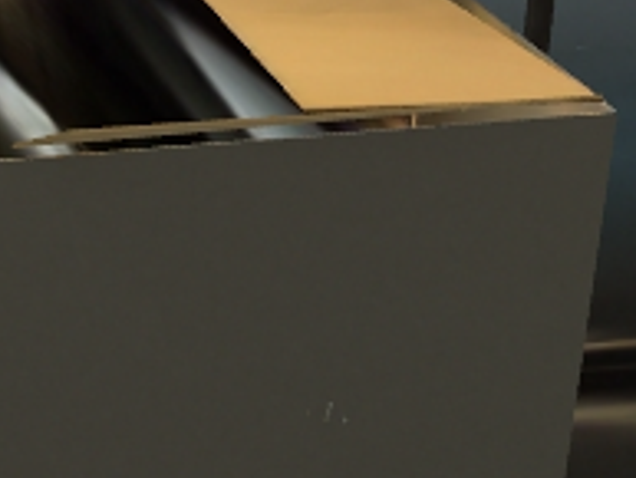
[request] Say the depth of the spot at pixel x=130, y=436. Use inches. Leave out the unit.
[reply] 39.6
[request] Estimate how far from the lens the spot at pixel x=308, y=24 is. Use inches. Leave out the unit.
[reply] 45.1
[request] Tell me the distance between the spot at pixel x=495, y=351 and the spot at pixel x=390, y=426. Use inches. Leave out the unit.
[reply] 3.4
